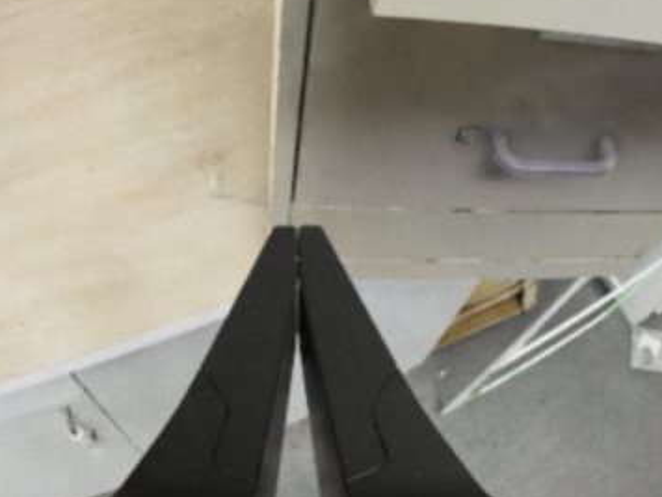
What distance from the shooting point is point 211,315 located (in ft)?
1.894

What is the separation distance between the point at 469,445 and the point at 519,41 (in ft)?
4.059

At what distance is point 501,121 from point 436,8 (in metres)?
0.289

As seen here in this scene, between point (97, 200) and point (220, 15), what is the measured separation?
30.7 centimetres

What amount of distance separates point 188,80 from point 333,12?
0.421 metres

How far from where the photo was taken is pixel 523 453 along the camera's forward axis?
1.413 metres

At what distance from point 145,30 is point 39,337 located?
16.17 inches

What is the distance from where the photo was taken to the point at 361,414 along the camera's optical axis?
0.079 meters

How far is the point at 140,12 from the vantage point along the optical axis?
0.749m

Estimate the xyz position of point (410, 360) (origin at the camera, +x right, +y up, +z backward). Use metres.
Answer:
(0.163, -0.232, -1.291)

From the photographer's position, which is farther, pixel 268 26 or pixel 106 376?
pixel 268 26

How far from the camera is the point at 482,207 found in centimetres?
49.7

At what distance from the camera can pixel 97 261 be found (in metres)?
0.576

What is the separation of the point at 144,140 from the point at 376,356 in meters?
0.614

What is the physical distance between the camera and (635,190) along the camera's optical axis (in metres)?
0.488

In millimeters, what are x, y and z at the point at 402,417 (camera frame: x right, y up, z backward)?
(9, -22, -79)

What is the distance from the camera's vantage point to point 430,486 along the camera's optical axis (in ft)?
0.232

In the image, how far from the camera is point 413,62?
353mm

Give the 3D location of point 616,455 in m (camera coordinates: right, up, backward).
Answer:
(0.707, -0.531, -1.423)
